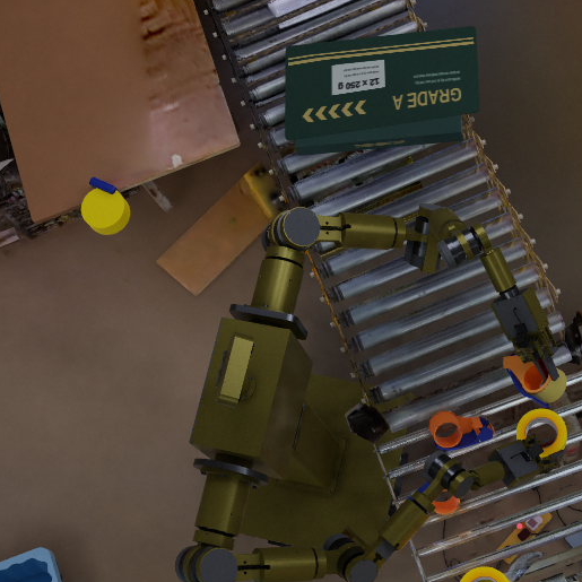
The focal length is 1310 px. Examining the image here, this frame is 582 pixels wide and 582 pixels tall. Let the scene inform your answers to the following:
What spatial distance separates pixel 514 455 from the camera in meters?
3.018

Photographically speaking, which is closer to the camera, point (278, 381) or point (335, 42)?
point (278, 381)

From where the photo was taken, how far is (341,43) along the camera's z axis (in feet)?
11.597

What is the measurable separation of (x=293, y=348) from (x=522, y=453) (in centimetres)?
60.0

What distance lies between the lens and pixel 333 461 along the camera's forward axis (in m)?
3.688

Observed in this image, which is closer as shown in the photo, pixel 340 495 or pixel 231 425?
pixel 231 425

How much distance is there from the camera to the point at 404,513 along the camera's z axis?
290.6cm

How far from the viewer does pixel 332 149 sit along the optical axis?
11.490ft

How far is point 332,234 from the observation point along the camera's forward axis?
10.001 feet

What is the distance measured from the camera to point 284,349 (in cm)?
290.2

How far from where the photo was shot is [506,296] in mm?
2852

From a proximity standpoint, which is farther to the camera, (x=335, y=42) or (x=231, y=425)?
(x=335, y=42)

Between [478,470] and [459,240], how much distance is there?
1.748 ft

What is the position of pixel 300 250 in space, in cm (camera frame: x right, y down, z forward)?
(2.1, -9.4, 305.1)

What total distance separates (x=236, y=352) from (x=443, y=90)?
109.4cm

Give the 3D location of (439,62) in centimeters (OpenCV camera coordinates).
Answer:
(38.6, -59.3, 346.5)

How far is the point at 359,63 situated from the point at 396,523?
1.274m
